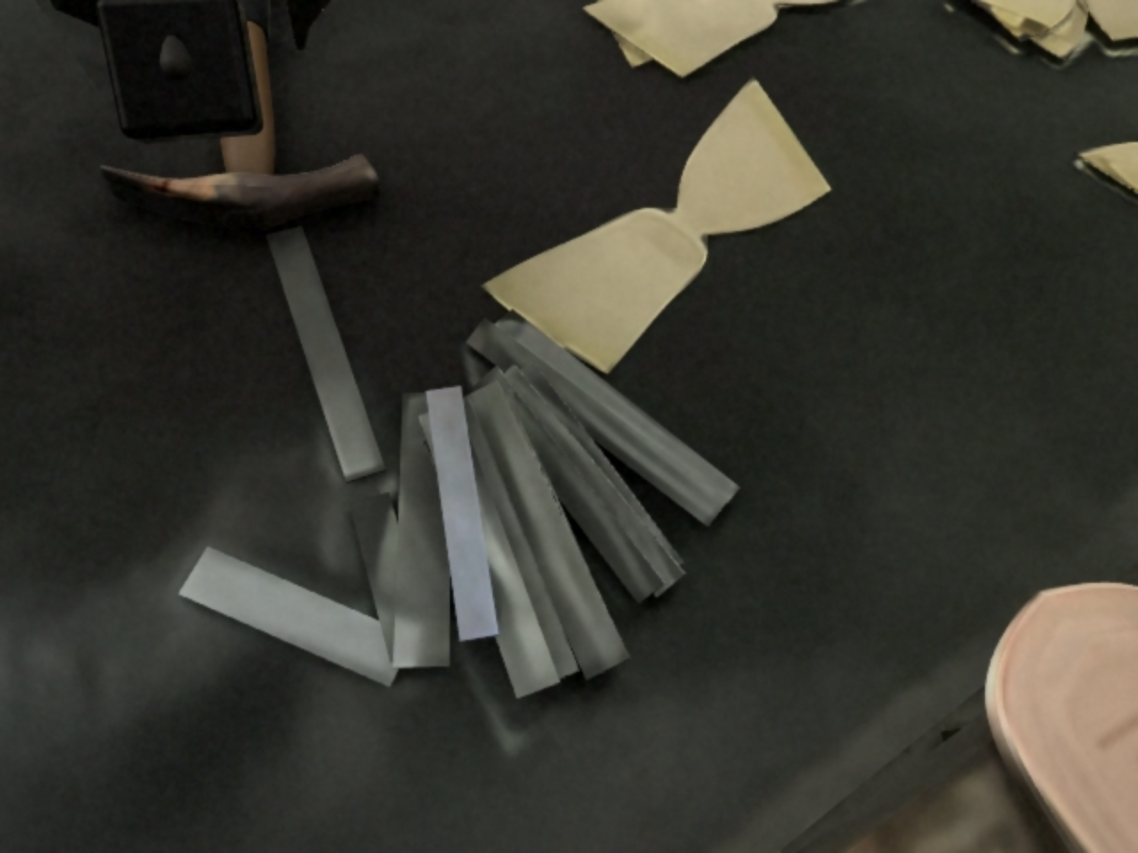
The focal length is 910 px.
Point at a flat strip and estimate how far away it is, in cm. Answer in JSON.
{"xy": [466, 510], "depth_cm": 37.8}
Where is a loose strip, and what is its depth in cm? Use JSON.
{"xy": [264, 610], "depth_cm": 37.6}
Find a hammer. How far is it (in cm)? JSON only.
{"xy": [249, 199], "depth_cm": 43.3}
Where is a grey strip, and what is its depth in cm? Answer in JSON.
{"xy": [381, 532], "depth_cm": 39.4}
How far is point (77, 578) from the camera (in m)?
0.38
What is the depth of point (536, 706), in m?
0.38
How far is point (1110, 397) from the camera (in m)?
0.47
